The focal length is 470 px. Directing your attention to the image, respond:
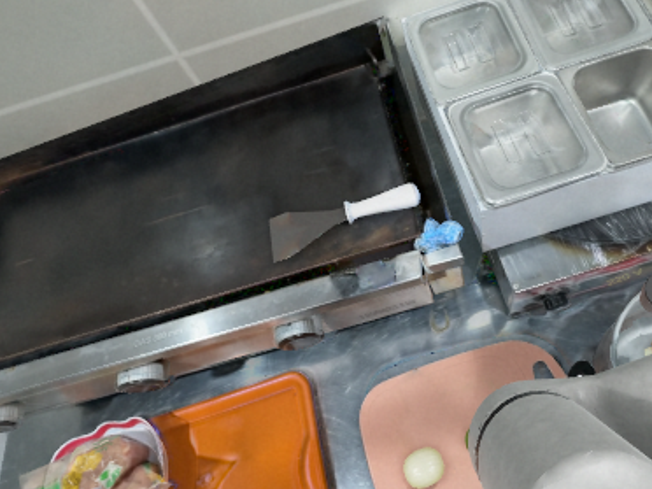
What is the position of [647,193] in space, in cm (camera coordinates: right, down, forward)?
(47.8, -7.6, 63.0)

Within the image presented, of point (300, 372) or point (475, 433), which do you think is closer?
point (475, 433)

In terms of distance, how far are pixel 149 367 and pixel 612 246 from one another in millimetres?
713

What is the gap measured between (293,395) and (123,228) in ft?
1.32

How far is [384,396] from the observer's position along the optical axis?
0.79 metres

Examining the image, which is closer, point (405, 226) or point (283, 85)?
point (405, 226)

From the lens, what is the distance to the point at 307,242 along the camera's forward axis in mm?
697

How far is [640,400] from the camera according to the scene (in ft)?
0.69

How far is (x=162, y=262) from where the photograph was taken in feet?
2.54

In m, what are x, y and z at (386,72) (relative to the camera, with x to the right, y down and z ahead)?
(0.116, -0.318, 0.850)

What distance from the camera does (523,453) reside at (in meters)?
0.19

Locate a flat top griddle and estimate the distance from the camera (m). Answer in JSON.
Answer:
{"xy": [62, 314], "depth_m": 0.785}

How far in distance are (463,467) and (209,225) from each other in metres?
0.55

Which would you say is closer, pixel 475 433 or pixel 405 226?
pixel 475 433

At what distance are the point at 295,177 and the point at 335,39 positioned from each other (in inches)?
9.59

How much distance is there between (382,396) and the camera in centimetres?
78.8

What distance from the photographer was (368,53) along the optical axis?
0.81 metres

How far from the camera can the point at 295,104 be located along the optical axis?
33.44 inches

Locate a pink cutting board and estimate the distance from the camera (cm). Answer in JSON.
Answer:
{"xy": [393, 426], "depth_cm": 76.1}

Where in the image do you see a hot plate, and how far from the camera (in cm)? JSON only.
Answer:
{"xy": [623, 255], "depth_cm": 64.6}
